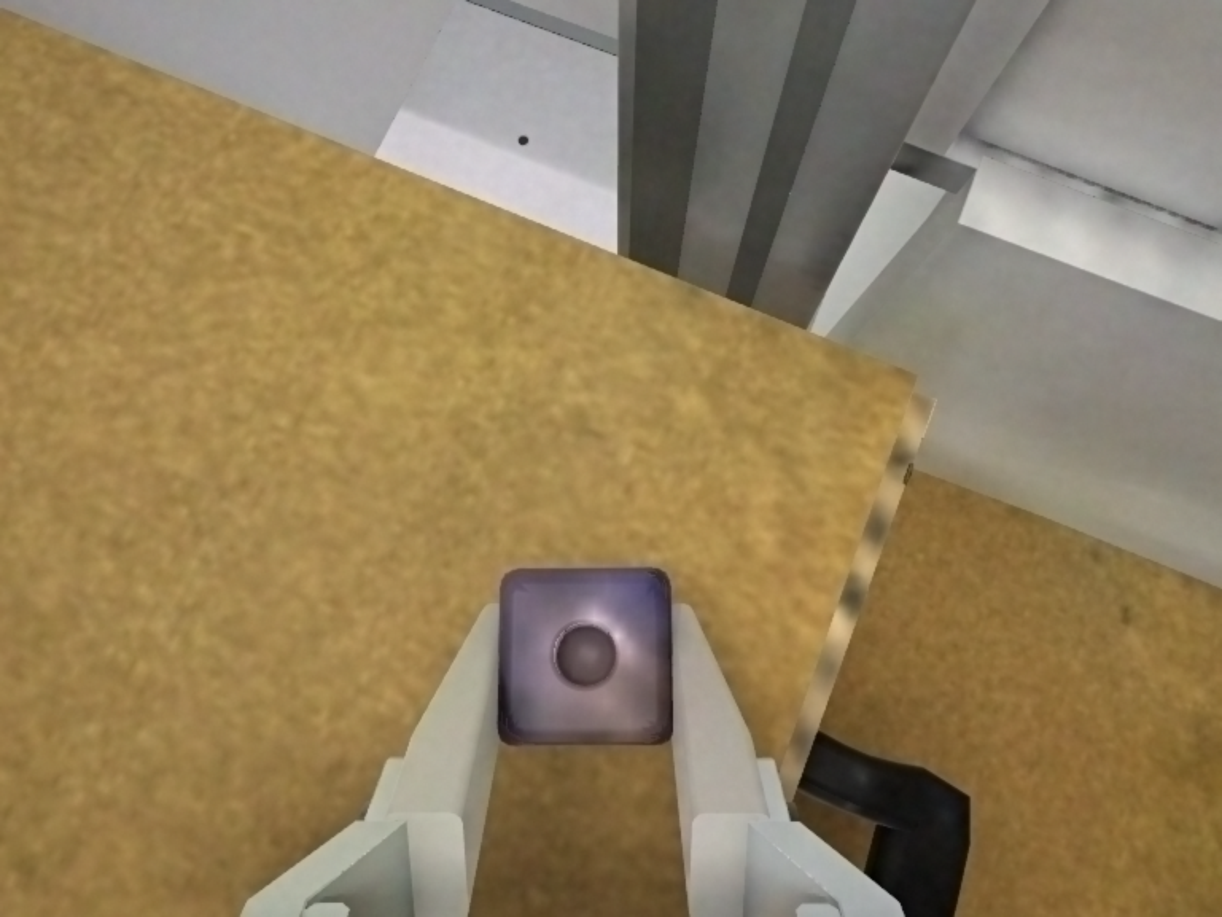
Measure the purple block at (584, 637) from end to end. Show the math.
True size ~ 3.4 cm
Opposite edges: (584, 566), (584, 744)
Apparent size = 744 - 566 = 178 px
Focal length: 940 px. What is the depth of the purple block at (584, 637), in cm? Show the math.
Depth = focal length * true size / apparent size = 940 * 3.4 / 178 = 18.0 cm
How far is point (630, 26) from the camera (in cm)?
23.5
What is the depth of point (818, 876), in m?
0.126
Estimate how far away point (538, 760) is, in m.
0.248
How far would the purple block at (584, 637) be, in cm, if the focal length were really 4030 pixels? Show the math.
Depth = focal length * true size / apparent size = 4030 * 3.4 / 178 = 77.0 cm
